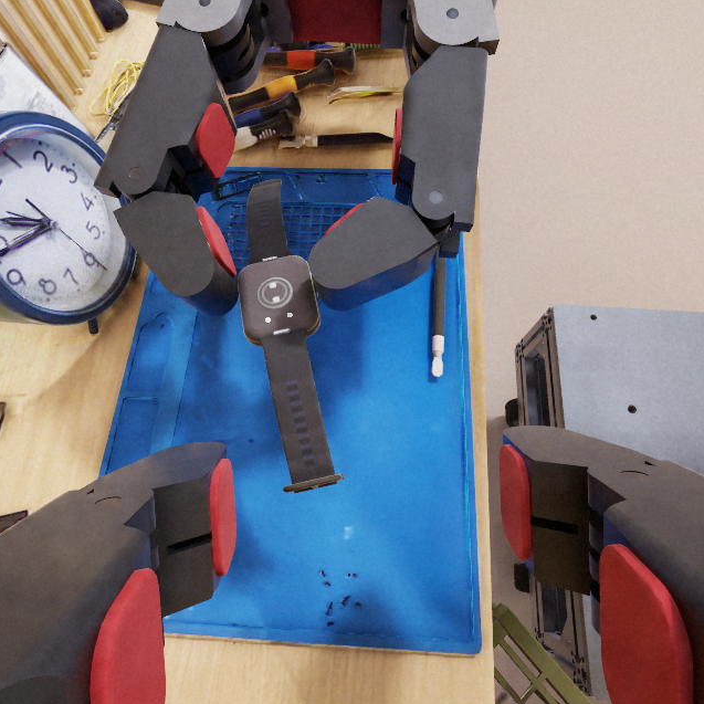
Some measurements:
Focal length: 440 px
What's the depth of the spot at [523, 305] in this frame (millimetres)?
Approximately 1134 mm
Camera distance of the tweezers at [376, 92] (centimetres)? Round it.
Approximately 37 cm
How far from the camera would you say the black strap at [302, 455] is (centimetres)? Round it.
Approximately 20 cm
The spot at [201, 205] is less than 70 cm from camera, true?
Yes
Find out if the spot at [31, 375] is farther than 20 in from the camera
No
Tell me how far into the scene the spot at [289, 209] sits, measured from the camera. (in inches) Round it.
Approximately 13 in
